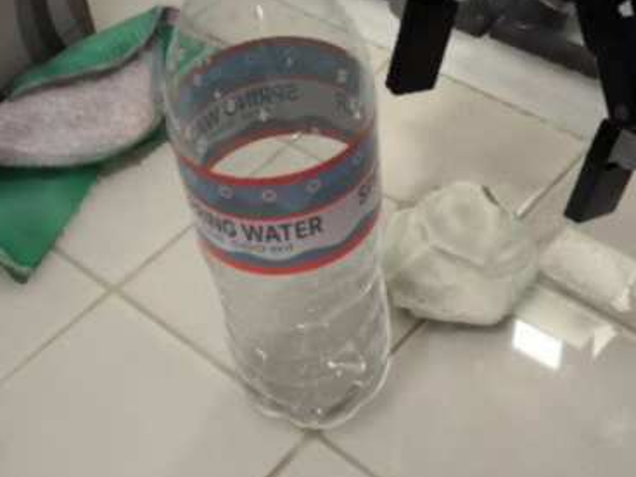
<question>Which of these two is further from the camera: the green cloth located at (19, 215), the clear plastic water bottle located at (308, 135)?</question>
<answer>the green cloth</answer>
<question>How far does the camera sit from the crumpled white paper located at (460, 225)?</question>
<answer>39.5 cm</answer>
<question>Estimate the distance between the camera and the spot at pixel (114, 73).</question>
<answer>48.3 cm</answer>
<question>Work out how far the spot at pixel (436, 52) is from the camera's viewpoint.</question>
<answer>38.9 cm</answer>
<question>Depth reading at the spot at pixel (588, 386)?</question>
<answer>37.8 cm</answer>
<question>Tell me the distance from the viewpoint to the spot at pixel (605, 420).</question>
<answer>36.7 cm</answer>
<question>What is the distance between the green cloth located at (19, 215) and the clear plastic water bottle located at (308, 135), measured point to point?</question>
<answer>22.4 cm</answer>
